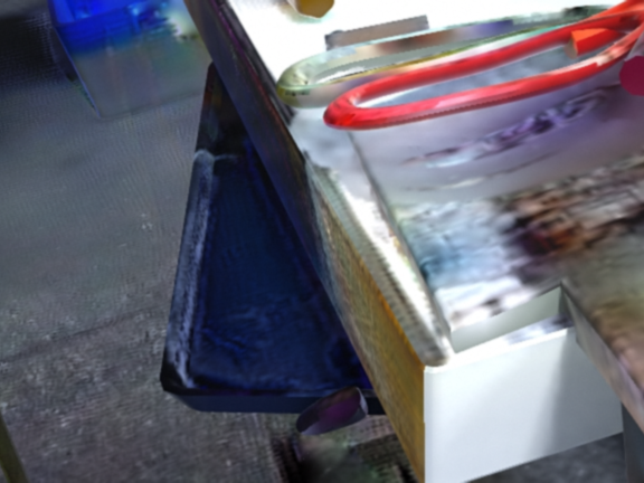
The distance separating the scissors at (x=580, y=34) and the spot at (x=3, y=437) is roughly 45.6 inches.
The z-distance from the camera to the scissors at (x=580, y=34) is 13.6 inches.
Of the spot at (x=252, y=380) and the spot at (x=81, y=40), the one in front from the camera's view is the spot at (x=252, y=380).
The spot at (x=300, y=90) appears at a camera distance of 13.9 inches.
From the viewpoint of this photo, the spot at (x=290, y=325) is 15.5 inches away.
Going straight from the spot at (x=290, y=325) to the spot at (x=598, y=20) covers 5.3 inches.
